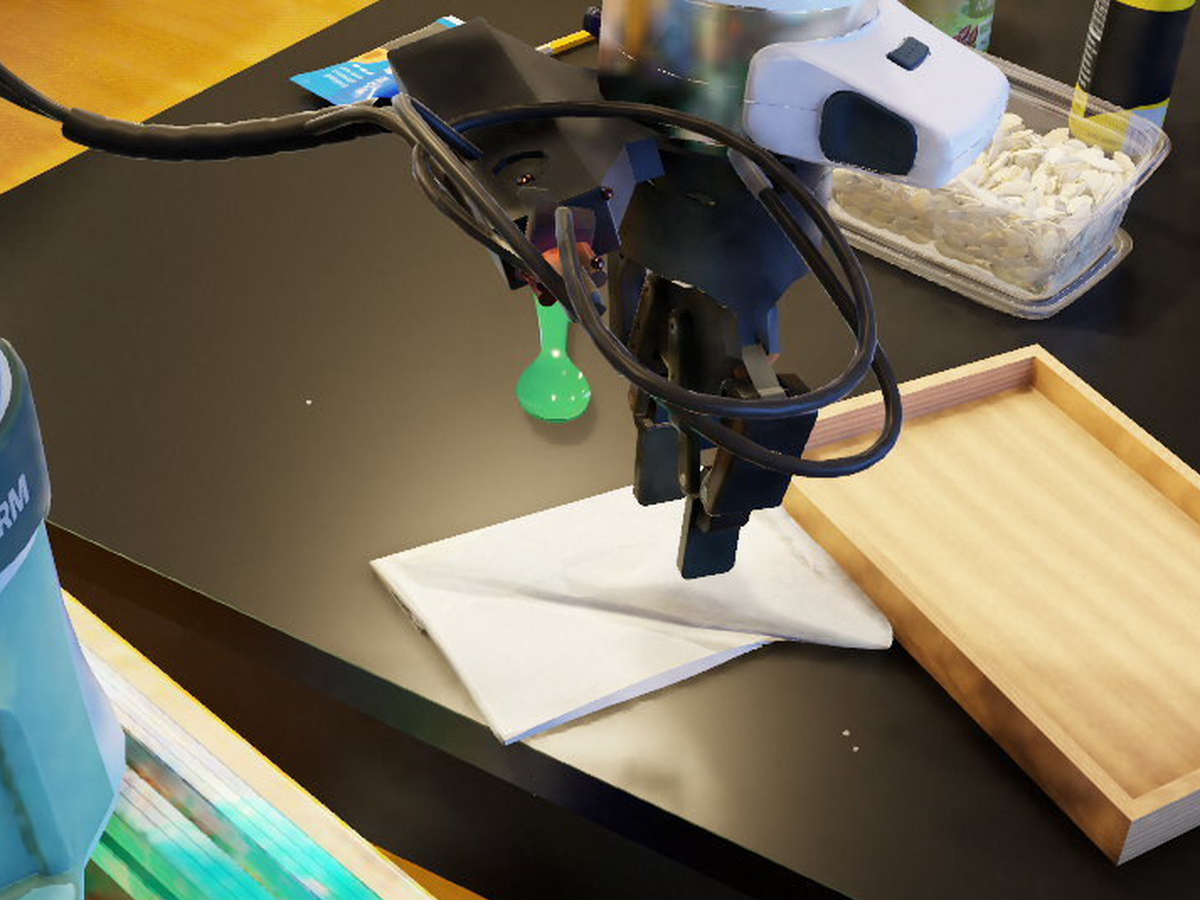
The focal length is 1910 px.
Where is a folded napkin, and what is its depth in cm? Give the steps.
Pixel: (610, 609)
Endpoints: (437, 648), (824, 550)
Span in the image = √((824 - 437)² + (648 - 550)²) = 399 px
Actual span ≈ 17.5 cm
Distance = focal length · actual span / span in the image = 1910 · 17.5 / 399 = 83.8 cm
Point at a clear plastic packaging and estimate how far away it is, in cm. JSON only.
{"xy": [965, 280], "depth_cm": 104.6}
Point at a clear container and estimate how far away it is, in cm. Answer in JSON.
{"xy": [1015, 253], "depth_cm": 102.7}
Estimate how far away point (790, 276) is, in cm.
64.2
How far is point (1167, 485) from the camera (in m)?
0.91
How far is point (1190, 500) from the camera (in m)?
0.90
